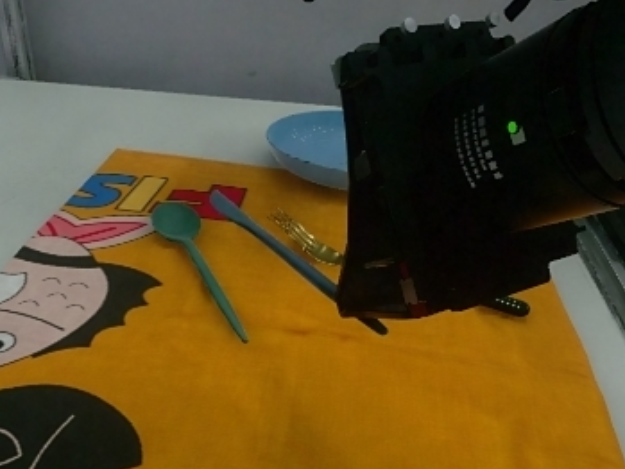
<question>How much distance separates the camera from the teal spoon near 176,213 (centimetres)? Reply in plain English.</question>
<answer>52.1 cm, roughly.</answer>
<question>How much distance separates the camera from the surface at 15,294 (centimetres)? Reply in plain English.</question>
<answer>41.8 cm, roughly.</answer>
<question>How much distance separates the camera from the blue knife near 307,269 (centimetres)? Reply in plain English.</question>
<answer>33.8 cm, roughly.</answer>
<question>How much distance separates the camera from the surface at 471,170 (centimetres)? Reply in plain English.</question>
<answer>20.0 cm, roughly.</answer>
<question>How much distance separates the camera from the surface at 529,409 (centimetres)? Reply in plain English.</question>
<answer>37.3 cm, roughly.</answer>
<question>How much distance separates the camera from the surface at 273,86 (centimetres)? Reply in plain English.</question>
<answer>92.4 cm, roughly.</answer>
